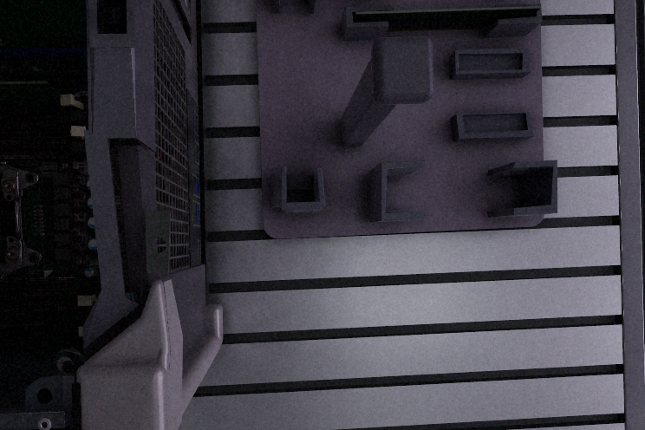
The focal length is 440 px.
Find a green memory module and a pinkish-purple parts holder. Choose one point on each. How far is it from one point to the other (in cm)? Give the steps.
Green memory module: at (447, 22), depth ≈ 33.1 cm
Pinkish-purple parts holder: at (452, 157), depth ≈ 34.7 cm
Offset across the image ≈ 9.7 cm
Depth offset = 34.7 - 33.1 = 1.6 cm
Total distance = sqrt(offset across the image^2 + depth offset^2) = sqrt(9.7^2 + 1.6^2) = 9.8 cm
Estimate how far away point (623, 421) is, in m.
0.362
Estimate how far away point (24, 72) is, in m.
0.305
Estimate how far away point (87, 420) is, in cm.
17.1
